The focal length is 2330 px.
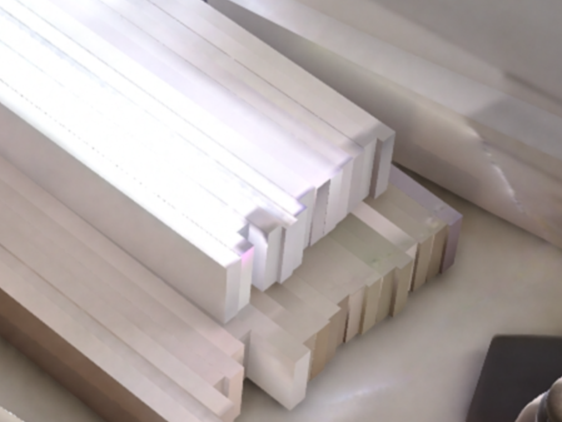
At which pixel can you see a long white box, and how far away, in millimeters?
[61, 118], 1519 millimeters

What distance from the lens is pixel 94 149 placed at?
1.503 metres

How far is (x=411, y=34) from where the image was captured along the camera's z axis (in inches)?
63.63

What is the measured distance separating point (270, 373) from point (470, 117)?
0.233 m

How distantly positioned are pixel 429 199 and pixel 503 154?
6.3 cm

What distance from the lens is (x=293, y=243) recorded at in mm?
1490

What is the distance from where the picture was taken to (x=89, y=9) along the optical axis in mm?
1590

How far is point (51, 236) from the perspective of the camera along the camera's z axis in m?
1.524

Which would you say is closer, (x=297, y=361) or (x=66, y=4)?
(x=297, y=361)

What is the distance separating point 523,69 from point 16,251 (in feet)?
1.210

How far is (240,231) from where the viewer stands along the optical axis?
146.7cm

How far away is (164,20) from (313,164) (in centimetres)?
16.5

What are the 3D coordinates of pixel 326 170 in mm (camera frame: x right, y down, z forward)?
(29, -26, 1503)

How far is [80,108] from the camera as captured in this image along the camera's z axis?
1.527 meters

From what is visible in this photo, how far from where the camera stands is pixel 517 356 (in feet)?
4.996

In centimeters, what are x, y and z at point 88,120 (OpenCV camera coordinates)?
(-12.6, -5.9, 152.0)

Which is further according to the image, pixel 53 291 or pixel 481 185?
pixel 481 185
